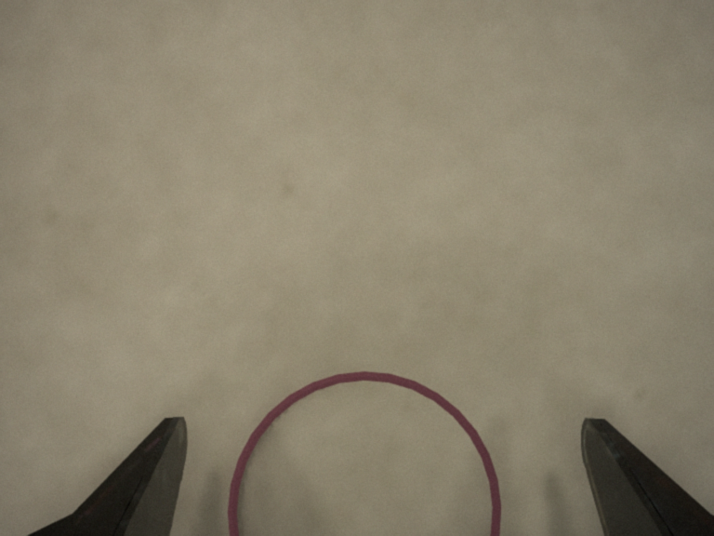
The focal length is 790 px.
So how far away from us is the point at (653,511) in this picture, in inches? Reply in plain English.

Looks like 3.8 inches.

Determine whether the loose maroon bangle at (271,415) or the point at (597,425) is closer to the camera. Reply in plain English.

The point at (597,425) is in front.

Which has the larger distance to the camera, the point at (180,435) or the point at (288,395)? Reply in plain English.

Probably the point at (288,395).

